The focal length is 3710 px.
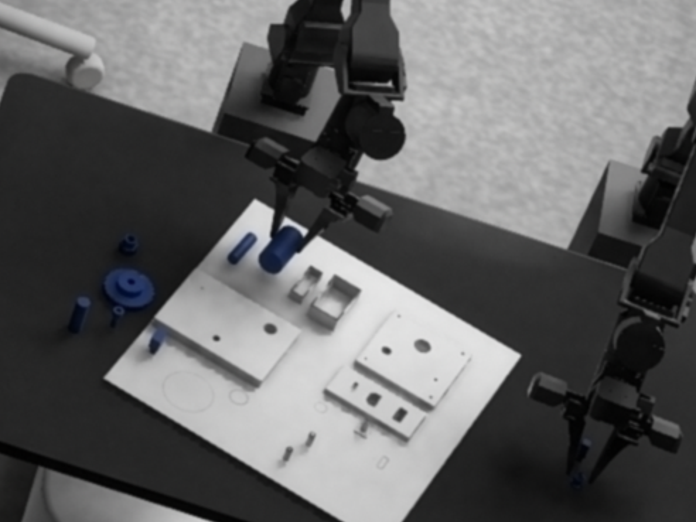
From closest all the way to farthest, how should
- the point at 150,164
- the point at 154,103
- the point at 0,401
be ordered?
the point at 0,401
the point at 150,164
the point at 154,103

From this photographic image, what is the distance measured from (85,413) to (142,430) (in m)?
0.069

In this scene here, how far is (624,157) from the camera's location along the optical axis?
6.173 meters

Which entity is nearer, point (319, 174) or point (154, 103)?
point (319, 174)

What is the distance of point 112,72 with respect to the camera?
597.2 centimetres

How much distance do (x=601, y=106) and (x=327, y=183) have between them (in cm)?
190.5

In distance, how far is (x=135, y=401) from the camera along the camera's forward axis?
4328mm

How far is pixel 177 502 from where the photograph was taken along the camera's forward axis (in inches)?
167.62

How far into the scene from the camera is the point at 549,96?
6.223 m

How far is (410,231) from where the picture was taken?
4.646 metres

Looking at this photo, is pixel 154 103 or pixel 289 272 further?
pixel 154 103

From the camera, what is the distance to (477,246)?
4.660 m

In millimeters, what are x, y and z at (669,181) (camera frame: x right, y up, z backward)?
(404, 99, -4686)

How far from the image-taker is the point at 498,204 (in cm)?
601.4

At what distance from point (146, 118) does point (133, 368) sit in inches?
16.79

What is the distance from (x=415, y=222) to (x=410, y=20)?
5.374 feet

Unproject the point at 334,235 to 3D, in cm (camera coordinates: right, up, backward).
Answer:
(-1.7, 3.2, -460.3)
